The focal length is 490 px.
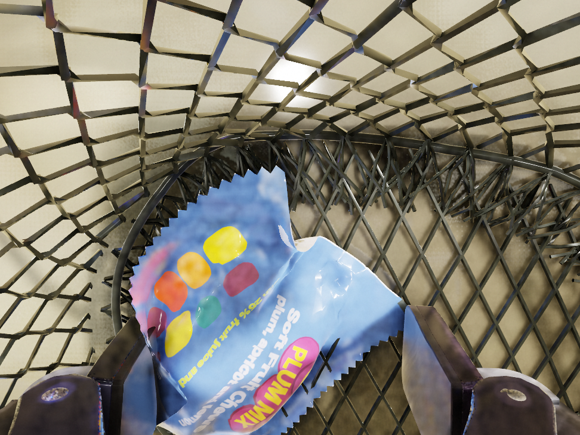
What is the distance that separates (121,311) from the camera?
14.3 centimetres

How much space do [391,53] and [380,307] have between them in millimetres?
63

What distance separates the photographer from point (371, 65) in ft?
0.390

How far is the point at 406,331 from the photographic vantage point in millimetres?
121

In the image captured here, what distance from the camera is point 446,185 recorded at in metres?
0.121

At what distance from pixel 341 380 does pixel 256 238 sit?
0.059 meters

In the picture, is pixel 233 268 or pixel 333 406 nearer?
pixel 233 268

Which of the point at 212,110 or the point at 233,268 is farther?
the point at 212,110

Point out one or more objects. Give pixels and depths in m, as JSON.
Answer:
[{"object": "black basket", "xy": [287, 133], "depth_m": 0.122}]

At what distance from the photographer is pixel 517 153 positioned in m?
0.119

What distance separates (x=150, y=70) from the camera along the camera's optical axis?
12.7cm

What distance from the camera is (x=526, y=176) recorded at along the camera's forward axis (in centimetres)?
11.9

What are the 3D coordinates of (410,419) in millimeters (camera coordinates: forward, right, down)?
(138, 34, 56)

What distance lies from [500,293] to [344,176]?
0.051 m

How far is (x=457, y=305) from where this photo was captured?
0.422ft

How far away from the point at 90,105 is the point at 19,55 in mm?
23

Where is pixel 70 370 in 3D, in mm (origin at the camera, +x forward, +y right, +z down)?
(96, -42, 30)
